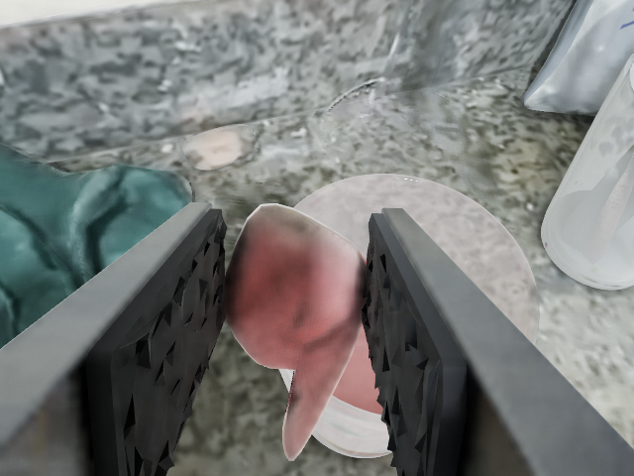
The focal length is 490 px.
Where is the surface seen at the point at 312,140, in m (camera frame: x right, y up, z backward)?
(-0.003, 0.055, -0.276)

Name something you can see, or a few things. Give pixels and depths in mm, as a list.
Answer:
- pink resin scrap (266,297): 89 mm

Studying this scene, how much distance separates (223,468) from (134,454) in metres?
0.153

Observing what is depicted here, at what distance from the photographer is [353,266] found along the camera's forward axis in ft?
0.292

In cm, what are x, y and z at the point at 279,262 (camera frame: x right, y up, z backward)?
(-0.7, -0.4, -8.8)

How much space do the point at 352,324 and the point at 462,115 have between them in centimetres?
23.4

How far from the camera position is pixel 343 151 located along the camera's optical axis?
0.893 feet

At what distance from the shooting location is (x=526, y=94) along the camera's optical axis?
0.296 m

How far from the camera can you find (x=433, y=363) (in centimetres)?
4.2

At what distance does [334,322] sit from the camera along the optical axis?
0.296ft

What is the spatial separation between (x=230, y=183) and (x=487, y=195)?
0.445 ft

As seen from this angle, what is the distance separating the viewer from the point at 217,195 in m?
0.252

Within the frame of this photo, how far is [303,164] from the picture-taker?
0.266 m

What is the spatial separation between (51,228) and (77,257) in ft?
0.056

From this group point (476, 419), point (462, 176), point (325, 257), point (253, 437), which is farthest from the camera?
point (462, 176)

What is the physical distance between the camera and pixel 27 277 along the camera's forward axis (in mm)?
192

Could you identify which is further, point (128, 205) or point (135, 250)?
point (128, 205)

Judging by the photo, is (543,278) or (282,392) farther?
(543,278)
